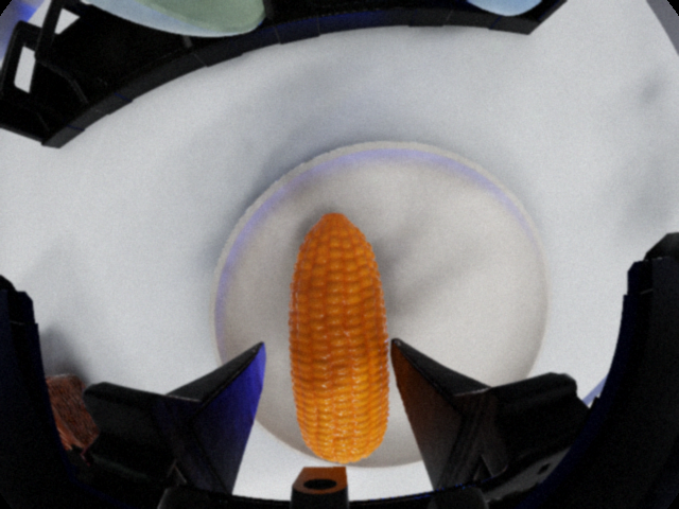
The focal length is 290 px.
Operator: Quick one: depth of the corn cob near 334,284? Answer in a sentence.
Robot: In this image, the depth of the corn cob near 334,284 is roughly 0.117 m.
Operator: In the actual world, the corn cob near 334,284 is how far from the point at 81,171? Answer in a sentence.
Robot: distance from the corn cob near 334,284 to the point at 81,171 is roughly 0.220 m
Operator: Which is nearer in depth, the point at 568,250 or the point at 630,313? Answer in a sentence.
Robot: Of the two, the point at 568,250 and the point at 630,313, the one nearest the camera is the point at 630,313.
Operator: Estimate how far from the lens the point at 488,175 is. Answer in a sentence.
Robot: Along the camera's viewing axis, the point at 488,175 is 0.129 m out.
